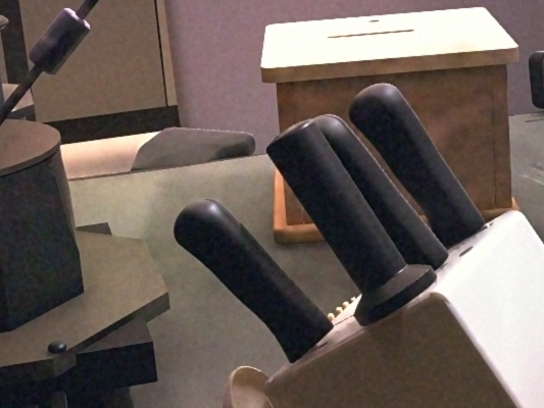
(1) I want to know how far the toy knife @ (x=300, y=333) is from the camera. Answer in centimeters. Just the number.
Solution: 36.4
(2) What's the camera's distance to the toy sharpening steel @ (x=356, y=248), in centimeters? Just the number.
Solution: 34.9
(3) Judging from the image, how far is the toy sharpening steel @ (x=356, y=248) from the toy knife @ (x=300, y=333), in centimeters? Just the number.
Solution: 3.2
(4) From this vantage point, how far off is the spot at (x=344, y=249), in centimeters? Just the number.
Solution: 35.0
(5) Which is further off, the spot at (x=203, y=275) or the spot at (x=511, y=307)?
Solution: spot at (x=203, y=275)
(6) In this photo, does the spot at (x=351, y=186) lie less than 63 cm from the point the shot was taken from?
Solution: Yep
